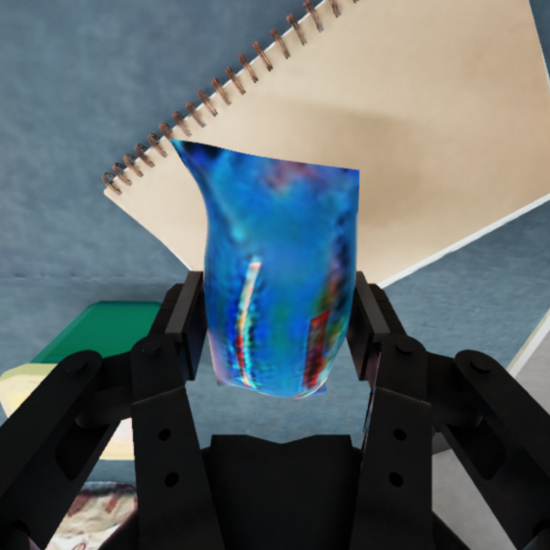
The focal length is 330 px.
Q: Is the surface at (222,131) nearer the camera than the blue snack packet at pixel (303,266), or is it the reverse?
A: The blue snack packet at pixel (303,266).
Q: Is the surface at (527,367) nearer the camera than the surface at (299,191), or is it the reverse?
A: The surface at (299,191).
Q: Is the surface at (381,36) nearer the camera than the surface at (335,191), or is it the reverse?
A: The surface at (335,191).
